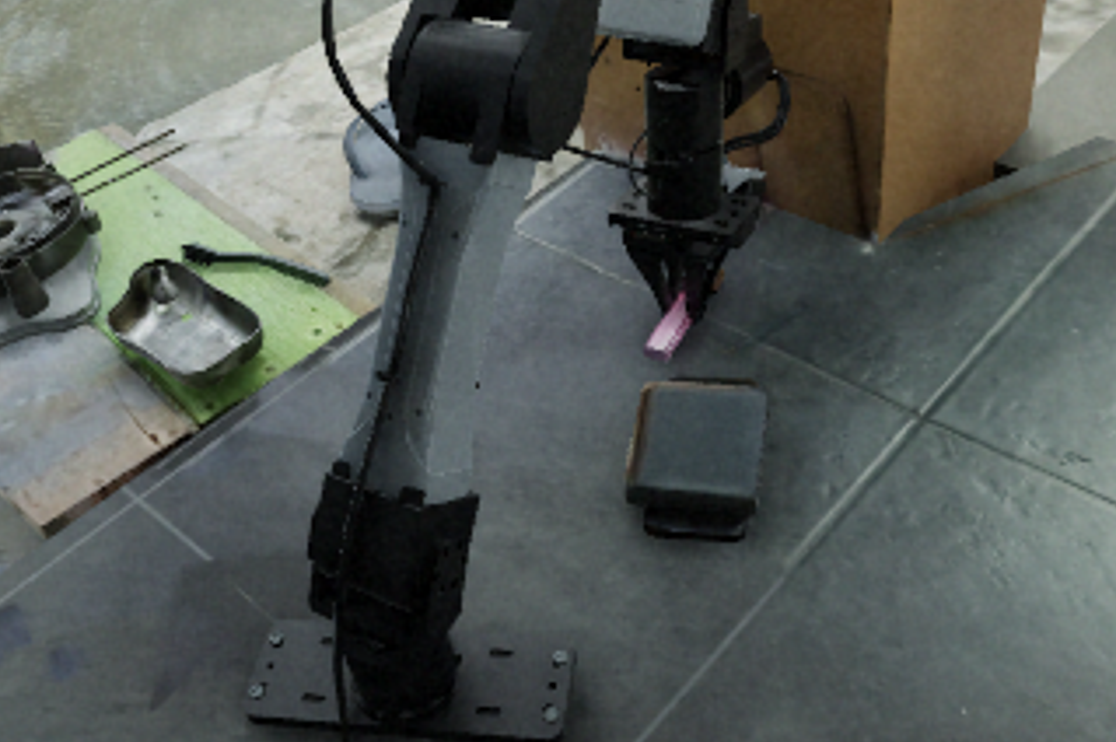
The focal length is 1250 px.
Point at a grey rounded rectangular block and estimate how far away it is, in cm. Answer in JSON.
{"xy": [694, 463], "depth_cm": 84.6}
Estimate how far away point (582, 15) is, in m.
0.659
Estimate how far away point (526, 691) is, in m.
0.742
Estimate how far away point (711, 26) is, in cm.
83.7
